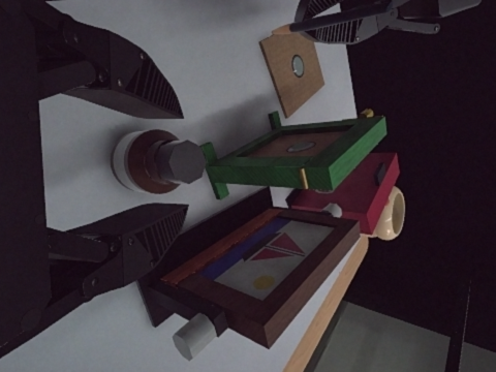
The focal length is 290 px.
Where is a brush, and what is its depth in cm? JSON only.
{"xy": [322, 23], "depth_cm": 21.4}
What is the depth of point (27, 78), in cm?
6.6
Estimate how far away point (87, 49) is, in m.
0.10
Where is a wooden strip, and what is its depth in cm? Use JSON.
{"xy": [177, 276], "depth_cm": 25.5}
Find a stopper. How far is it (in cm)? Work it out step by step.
Location: (177, 158)
Edge pixels: (158, 171), (203, 153)
Size in pixels = √((203 - 158)² + (171 - 153)²) = 48 px
Physical size ≈ 3.5 cm
Distance from the camera = focal length · physical size / size in pixels = 290 · 3.5 / 48 = 21.1 cm
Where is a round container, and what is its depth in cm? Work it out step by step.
Location: (134, 156)
Edge pixels: (144, 131), (146, 193)
Size in pixels = √((146 - 144)² + (193 - 131)²) = 62 px
Physical size ≈ 4.8 cm
Distance from the camera = focal length · physical size / size in pixels = 290 · 4.8 / 62 = 22.5 cm
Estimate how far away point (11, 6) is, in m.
0.06
